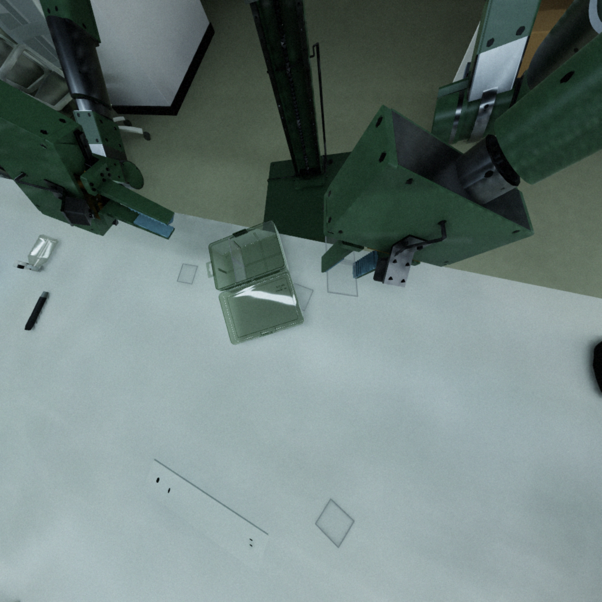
The clear grey-green hinged box located at (262,295) — depth? Reply in plain English.

I'd estimate 39.2 cm.

What's the range from the camera to the translucent bottle located at (42,251)? Reply in plain English.

Maybe 57.4 cm.

In the actual world, the clear rectangular sheet located at (331,512) is how far from the translucent bottle located at (42,251)? Reply in plain English.

Close to 104.9 cm.

From where the camera sits, does point (370,594) lie nearer than point (16,294)? Reply YES or NO.

YES

